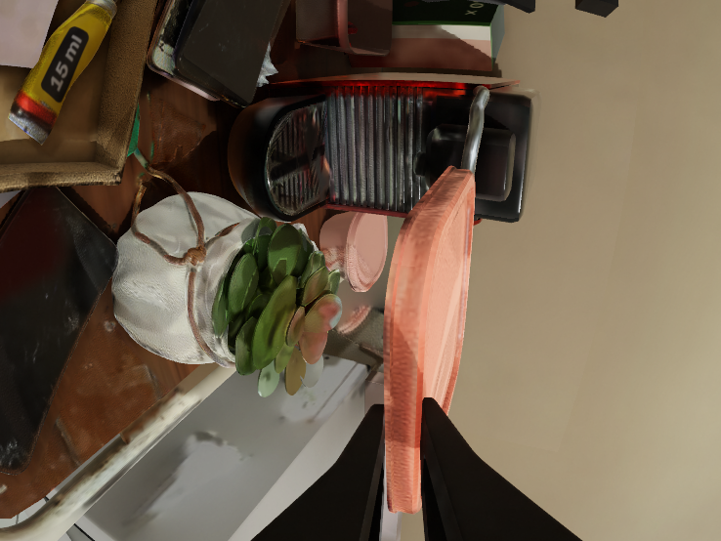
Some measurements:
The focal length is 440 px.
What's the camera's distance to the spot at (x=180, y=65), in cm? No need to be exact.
23 cm

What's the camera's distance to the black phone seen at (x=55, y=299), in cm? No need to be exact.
20 cm

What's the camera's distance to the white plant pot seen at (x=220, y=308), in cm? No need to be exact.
22 cm

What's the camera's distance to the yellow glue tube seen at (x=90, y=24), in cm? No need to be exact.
17 cm

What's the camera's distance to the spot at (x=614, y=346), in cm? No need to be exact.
54 cm

